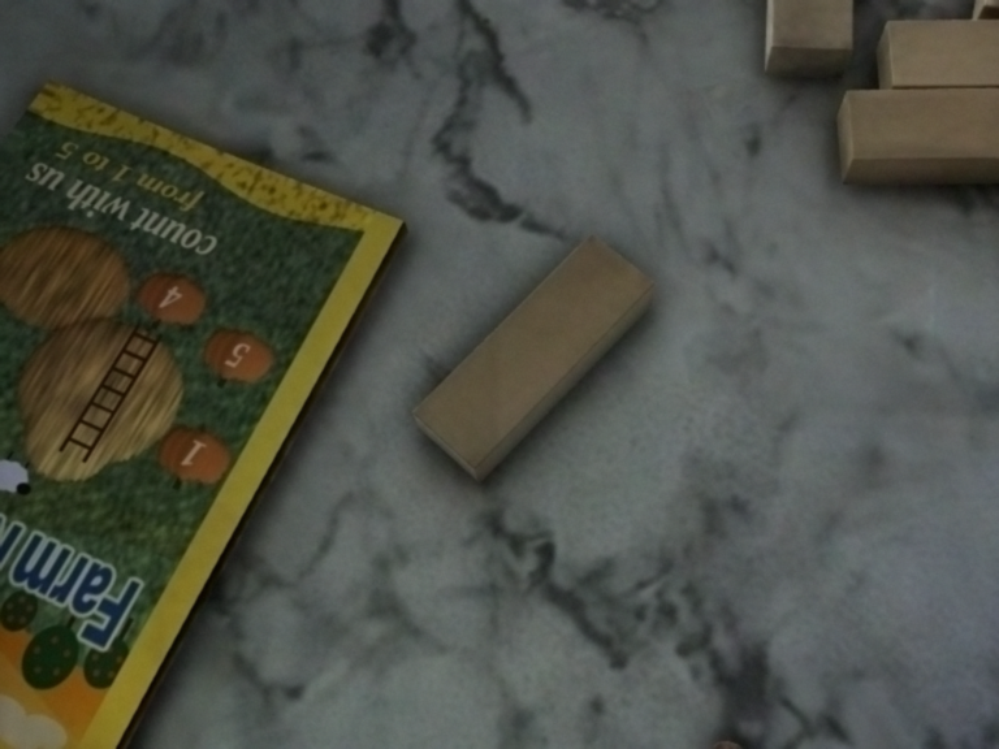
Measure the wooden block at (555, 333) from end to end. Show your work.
Real size: about 7.7 cm
Edges: (443, 450), (626, 260)
Size in the image = sqrt((626 - 443)^2 + (450 - 260)^2) = 264 px
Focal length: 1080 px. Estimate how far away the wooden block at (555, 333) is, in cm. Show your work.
Distance from the camera = focal length * real size / size in the image = 1080 * 7.7 / 264 = 31.5 cm
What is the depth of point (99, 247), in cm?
33.2
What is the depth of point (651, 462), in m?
0.305
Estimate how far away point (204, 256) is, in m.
0.330
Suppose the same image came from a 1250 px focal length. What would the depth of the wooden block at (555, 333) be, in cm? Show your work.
Distance from the camera = focal length * real size / size in the image = 1250 * 7.7 / 264 = 36.5 cm
